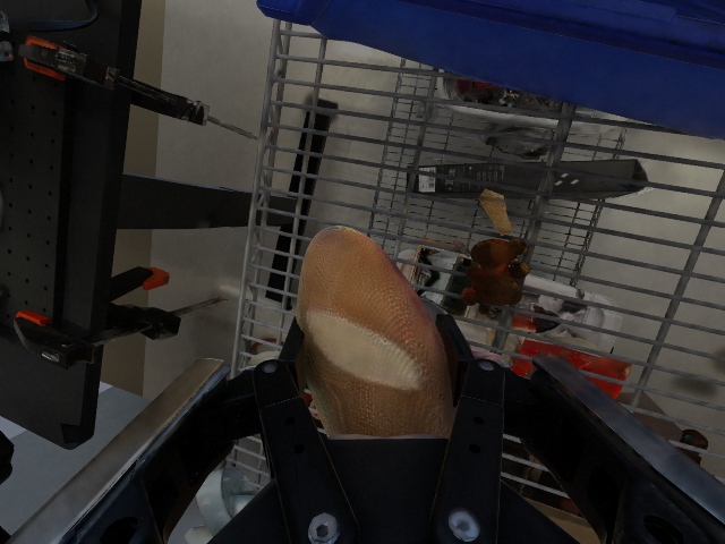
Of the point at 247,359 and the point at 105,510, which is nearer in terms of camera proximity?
the point at 105,510

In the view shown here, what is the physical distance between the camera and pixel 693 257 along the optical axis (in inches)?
10.16

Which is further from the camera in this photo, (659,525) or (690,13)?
(690,13)

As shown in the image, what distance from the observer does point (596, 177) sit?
0.262m

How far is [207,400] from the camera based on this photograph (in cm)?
9.8

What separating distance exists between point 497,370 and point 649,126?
260 millimetres

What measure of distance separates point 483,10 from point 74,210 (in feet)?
1.325

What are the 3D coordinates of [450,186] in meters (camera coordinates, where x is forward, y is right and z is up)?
(0.729, 0.191, 0.186)

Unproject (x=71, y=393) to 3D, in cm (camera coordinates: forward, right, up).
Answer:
(38.9, -33.8, -14.2)

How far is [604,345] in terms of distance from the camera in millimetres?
663

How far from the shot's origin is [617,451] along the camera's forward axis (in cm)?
8.1

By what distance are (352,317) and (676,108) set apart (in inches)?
9.45

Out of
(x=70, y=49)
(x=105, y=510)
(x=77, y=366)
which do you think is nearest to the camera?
(x=105, y=510)

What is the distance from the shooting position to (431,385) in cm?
12.2

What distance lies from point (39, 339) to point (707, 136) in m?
0.596

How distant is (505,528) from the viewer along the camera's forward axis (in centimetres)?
6.6

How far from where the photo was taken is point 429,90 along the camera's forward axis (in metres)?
0.284
